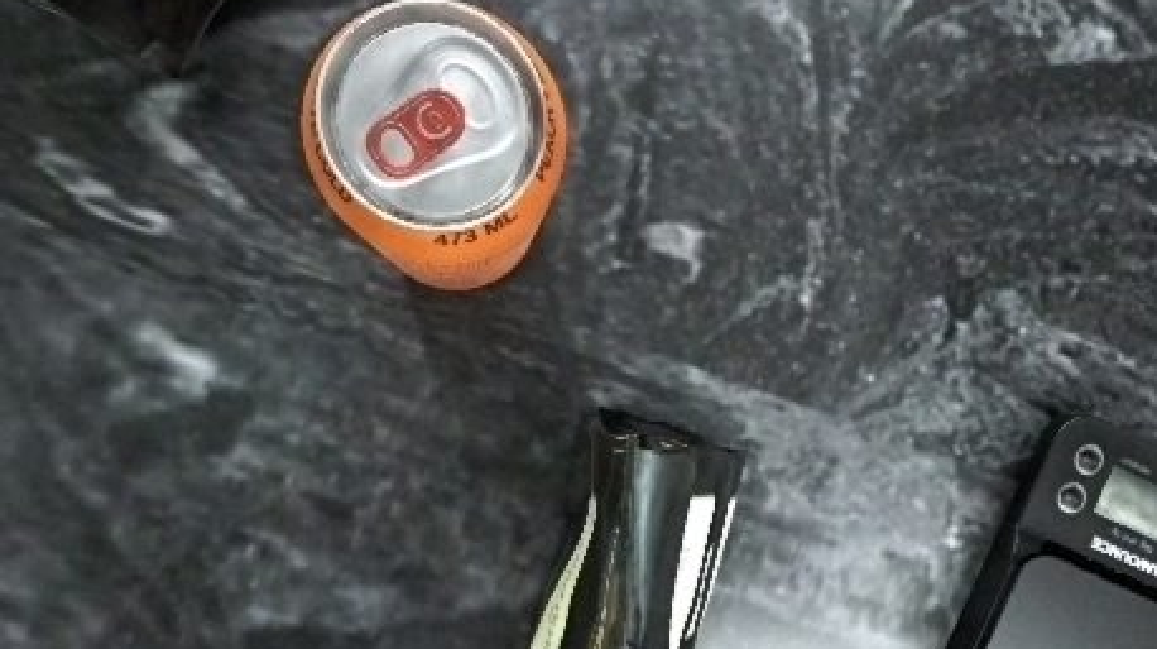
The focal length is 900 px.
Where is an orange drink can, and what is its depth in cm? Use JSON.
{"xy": [445, 180], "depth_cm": 22.0}
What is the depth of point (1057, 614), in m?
0.40
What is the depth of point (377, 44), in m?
0.21
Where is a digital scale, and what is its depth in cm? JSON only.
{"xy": [1077, 577], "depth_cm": 40.2}
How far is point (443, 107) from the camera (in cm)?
21.8
